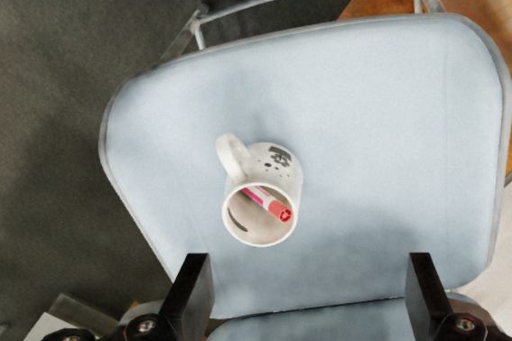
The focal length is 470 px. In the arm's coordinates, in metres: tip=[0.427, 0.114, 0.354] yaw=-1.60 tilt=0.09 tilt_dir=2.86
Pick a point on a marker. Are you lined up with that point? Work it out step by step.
Marker: pixel (256, 189)
Going straight down, the gripper lands at: (323, 36)
Gap right in the image: about -0.079 m
Gap up in the image: about -0.163 m
Image right, in the arm's axes = (cos(yaw), sin(yaw)) = (cos(-1.60), sin(-1.60)) = (-0.029, -1.000)
Image up, in the arm's axes = (-sin(yaw), cos(yaw)) = (1.000, -0.029)
Move = gap right * image right + gap up * image up = -0.079 * (-0.029, -1.000) + (-0.163) * (1.000, -0.029) = (-0.161, 0.084) m
New position = tip + move = (0.427, 0.114) + (-0.161, 0.084) = (0.266, 0.198) m
Distance to move = sqrt((-0.161)^2 + 0.084^2) = 0.182 m
Lined up (within 0.02 m)? 0.182 >= 0.02, so no
